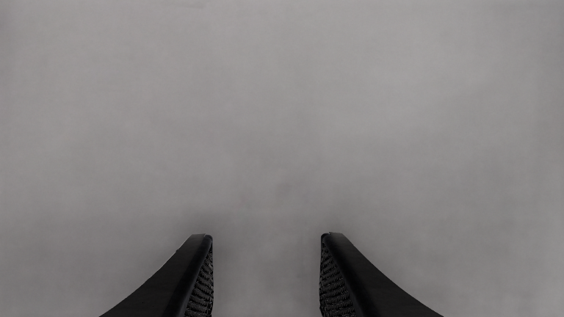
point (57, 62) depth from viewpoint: 16cm.
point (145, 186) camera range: 15cm.
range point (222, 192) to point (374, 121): 7cm.
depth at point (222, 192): 15cm.
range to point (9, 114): 15cm.
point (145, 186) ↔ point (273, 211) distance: 5cm.
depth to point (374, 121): 16cm.
